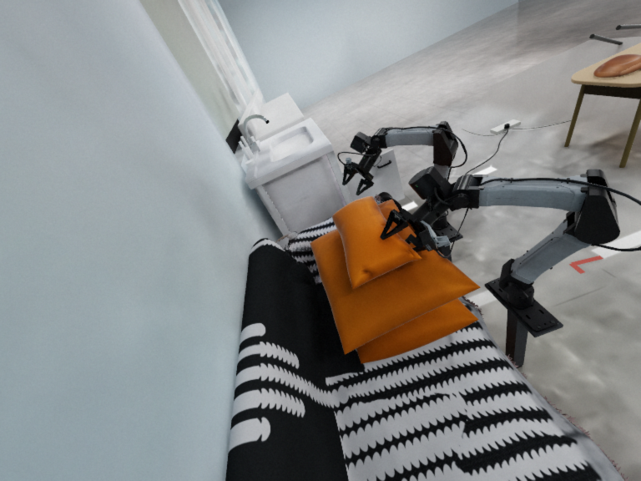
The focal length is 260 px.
the table seen at (615, 89) camera depth: 1.473 m.
viewer distance to the point at (366, 186): 1.137 m.
which farther the point at (278, 292) or the point at (406, 442): The point at (278, 292).
closest to lens, the small oblong orange cushion seen at (356, 239) or the point at (455, 206): The point at (455, 206).
measured distance the point at (387, 415) to the small oblong orange cushion seen at (356, 239): 0.510 m.
